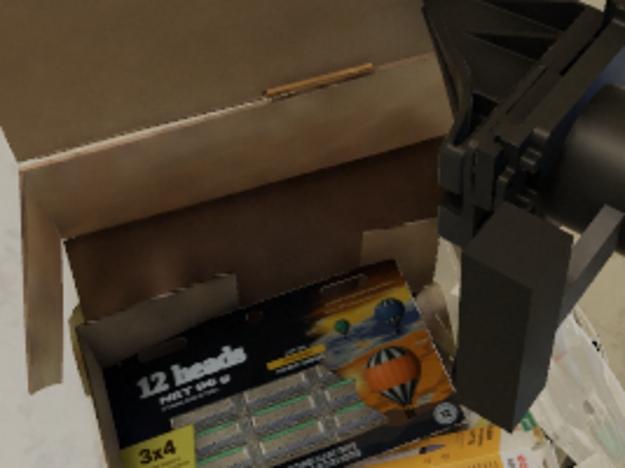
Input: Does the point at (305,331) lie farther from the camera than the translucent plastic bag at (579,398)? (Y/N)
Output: Y
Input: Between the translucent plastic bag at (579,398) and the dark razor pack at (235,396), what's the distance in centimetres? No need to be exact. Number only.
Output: 21
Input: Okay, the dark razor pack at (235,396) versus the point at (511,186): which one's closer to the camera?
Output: point at (511,186)
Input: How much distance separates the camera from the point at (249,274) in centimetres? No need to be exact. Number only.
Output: 70
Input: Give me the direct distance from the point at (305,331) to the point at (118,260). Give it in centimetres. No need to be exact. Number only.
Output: 14
